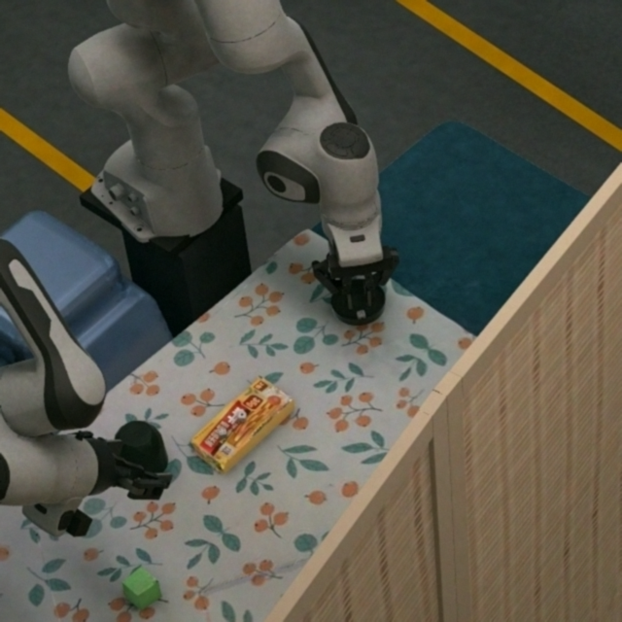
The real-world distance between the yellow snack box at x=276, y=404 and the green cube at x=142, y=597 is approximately 0.4 m.
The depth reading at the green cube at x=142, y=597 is 3.1 m.
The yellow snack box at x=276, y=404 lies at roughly 3.3 m from the camera.
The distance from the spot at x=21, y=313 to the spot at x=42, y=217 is 0.9 m.
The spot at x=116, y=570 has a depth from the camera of 3.2 m.
